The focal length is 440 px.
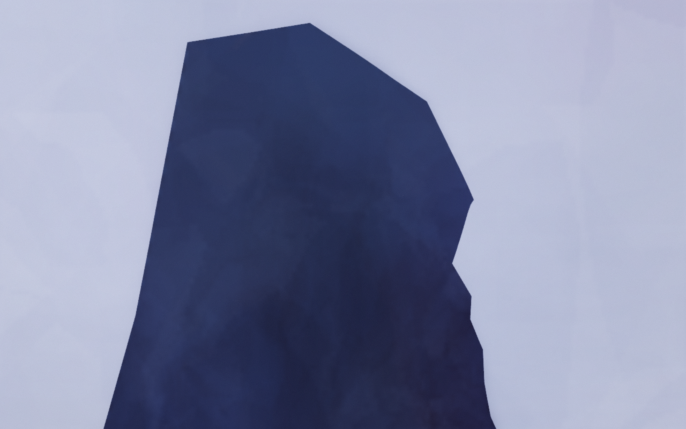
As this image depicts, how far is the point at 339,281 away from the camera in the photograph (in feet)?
0.395

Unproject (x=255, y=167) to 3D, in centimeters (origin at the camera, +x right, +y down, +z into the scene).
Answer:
(-2.5, -1.4, 12.7)

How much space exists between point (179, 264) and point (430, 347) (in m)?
0.073

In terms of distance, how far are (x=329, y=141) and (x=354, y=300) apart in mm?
45

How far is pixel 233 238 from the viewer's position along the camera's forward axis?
125mm

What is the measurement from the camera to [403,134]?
127 millimetres

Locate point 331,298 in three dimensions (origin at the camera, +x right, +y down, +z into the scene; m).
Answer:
(-0.003, 0.023, 0.119)

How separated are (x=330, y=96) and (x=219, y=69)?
3.4 cm

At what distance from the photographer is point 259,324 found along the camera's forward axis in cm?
11.9

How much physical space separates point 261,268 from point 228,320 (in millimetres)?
17

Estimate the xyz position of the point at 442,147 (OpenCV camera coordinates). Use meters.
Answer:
(0.029, -0.019, 0.127)

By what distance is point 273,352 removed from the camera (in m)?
0.117

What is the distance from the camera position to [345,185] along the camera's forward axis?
0.126 meters

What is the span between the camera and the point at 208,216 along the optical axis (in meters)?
0.126

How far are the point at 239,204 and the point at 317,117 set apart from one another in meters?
0.034

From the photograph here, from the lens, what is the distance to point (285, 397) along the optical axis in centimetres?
11.3

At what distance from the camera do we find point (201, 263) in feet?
0.411

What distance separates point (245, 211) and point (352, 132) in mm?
38
